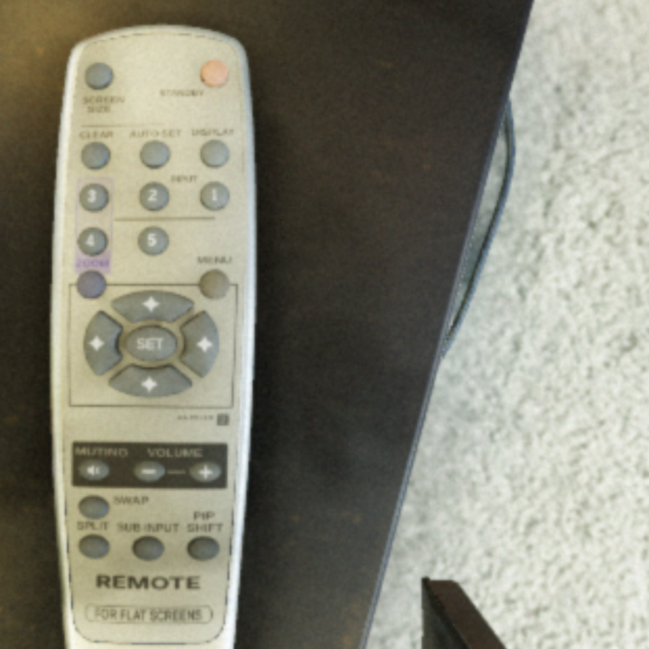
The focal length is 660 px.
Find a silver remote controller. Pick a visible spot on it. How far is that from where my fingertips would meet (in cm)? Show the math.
Where the fingertips would meet: at (203, 594), depth ≈ 13.9 cm
Silver remote controller: at (155, 199), depth ≈ 15.1 cm
Forward = object depth - fingertip depth = 15.1 - 13.9 = 1.2 cm
Right of the fingertips ≈ -1.2 cm
Down from the fingertips ≈ -8.5 cm
Distance = √(forward² + right² + down²) = √(1.2² + (-1.2)² + (-8.5)²) = 8.7 cm
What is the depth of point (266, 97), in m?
0.173
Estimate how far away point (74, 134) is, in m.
0.157
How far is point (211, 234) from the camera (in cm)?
15.2
